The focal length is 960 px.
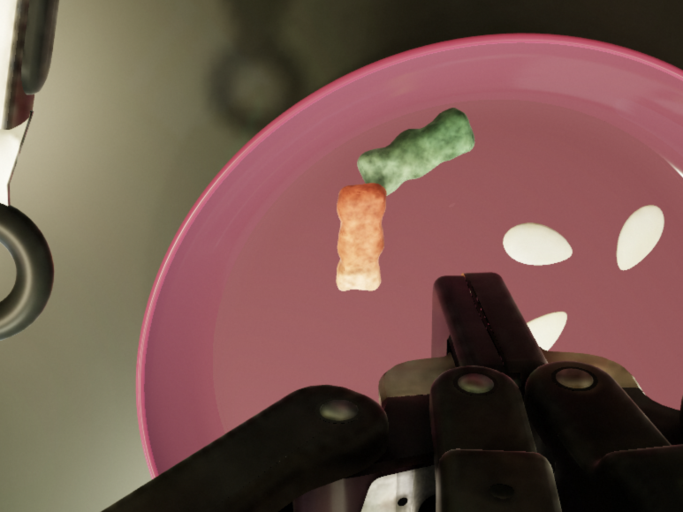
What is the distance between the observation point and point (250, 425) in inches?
4.48

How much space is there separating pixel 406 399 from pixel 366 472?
18 mm

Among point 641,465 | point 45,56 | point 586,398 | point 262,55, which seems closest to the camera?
point 641,465

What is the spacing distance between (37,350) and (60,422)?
23mm

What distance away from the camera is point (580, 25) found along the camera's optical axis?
0.246 metres

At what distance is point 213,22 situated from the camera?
239 mm

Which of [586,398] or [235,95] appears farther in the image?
[235,95]

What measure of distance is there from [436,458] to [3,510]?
0.208 m

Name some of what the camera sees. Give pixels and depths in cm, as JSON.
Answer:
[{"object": "pumpkin seed", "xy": [540, 249], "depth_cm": 25.9}, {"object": "orange sweet", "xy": [358, 229], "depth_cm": 24.5}, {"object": "green sweet", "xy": [428, 146], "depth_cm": 24.3}]

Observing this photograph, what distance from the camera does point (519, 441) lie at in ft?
0.363

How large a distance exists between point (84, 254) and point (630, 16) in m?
0.155

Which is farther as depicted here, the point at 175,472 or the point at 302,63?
the point at 302,63

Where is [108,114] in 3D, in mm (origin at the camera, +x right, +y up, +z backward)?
(-60, 36, -245)

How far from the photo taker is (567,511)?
0.113m

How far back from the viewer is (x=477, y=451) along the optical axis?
4.00 inches

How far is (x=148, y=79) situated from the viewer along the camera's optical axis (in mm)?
243

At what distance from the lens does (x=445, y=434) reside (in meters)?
0.112

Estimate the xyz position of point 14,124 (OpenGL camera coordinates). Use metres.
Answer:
(-0.048, 0.019, -0.140)
